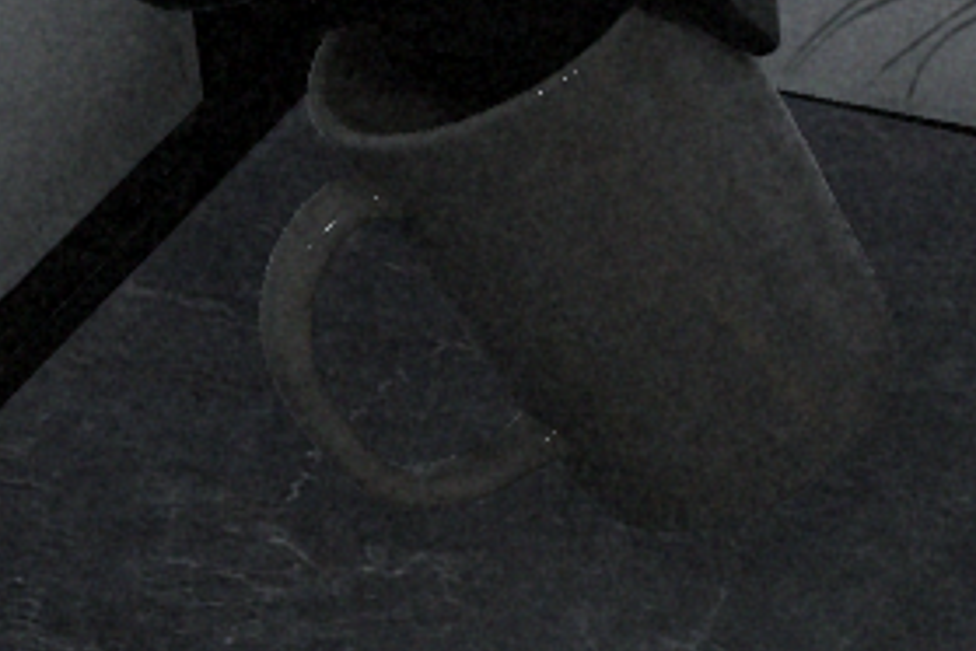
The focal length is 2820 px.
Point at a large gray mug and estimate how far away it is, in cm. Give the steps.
Pixel: (536, 204)
Edge pixels: (273, 378), (818, 167)
Size in the image = sqrt((818 - 273)^2 + (378 - 167)^2) = 584 px
True size ≈ 11.5 cm
Distance from the camera = focal length * true size / size in the image = 2820 * 11.5 / 584 = 55.5 cm
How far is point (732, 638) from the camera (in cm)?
64.9
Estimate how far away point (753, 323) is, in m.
0.547
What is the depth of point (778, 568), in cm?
66.9
